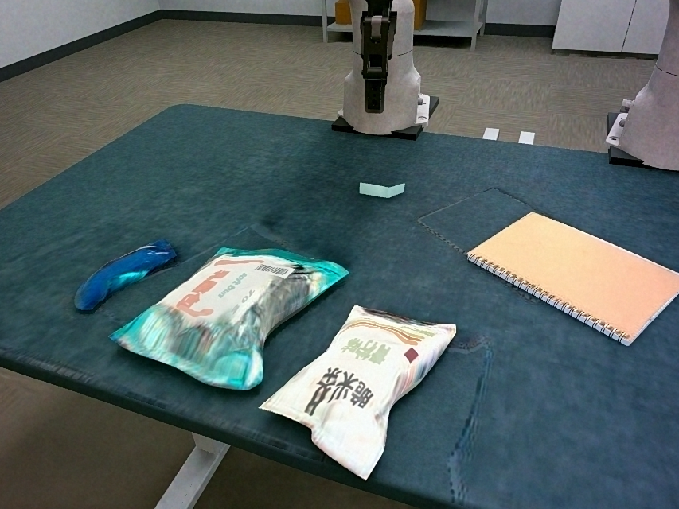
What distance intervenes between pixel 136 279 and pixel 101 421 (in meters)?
0.906

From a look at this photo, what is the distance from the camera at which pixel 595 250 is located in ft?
2.213

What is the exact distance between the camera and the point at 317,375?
1.566 feet

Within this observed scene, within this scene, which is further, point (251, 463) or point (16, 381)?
point (16, 381)

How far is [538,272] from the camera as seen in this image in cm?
64.2

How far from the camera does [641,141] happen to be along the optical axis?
33.68 inches

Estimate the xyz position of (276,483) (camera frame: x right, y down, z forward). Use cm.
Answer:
(-14.9, 54.4, 122.0)

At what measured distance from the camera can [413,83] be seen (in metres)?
0.963

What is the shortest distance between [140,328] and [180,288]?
0.066m

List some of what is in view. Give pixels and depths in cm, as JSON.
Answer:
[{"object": "white snack bag", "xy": [350, 402], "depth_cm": 45.3}, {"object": "tan notebook", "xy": [585, 272], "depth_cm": 64.0}]

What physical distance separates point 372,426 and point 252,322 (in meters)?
0.179

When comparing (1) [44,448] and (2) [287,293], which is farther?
(1) [44,448]

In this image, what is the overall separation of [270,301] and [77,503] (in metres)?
0.976

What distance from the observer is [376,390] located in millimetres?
466

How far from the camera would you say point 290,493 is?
3.941 ft

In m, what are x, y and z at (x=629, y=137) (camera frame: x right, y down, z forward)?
(0.482, -0.195, 0.874)

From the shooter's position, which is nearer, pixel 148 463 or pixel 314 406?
pixel 314 406

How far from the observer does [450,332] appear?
55.5cm
